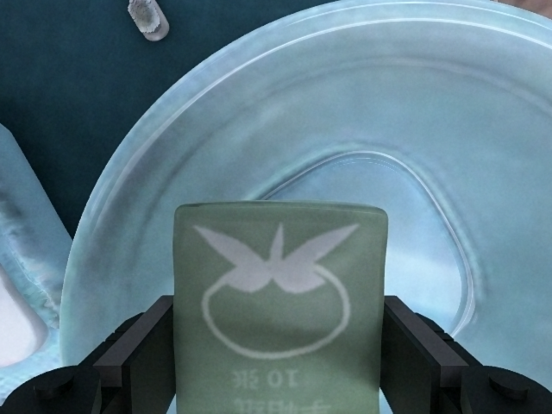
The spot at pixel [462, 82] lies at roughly 12.8 cm from the camera.
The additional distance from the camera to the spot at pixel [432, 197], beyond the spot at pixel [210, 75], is 9.6 cm.
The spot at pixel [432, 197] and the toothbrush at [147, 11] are 20.9 cm apart.
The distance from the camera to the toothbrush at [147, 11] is 18.4 cm.
